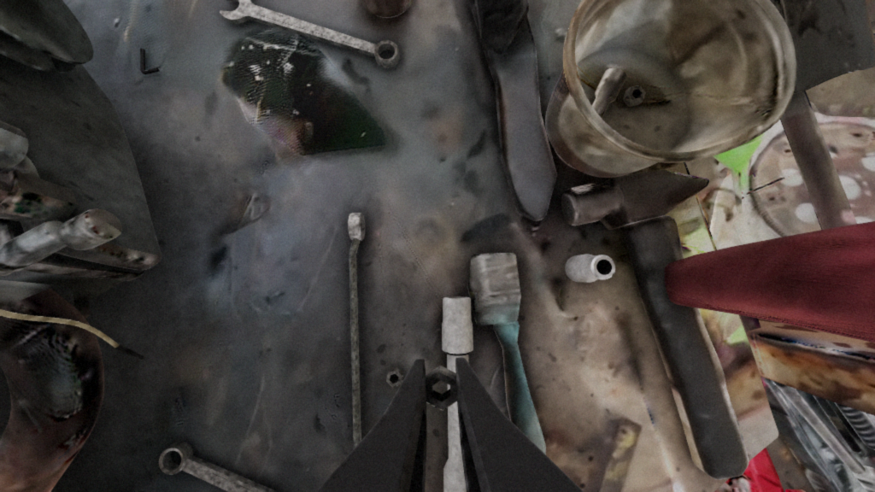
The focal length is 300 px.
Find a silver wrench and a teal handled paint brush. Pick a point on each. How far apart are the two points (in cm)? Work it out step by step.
Silver wrench: pixel (278, 20), depth ≈ 24.4 cm
Teal handled paint brush: pixel (484, 286), depth ≈ 21.9 cm
Difference across the image ≈ 27.2 cm
Depth difference = 24.4 − 21.9 = 2.5 cm
Total distance = √(difference across the image² + depth difference²) = √(27.2² + 2.5²) = 27.3 cm
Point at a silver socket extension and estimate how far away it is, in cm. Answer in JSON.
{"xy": [460, 316], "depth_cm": 20.7}
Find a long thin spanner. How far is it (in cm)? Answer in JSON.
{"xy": [356, 231], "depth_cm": 21.4}
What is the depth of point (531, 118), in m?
0.232
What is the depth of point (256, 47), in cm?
24.9
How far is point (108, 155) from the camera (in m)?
0.192
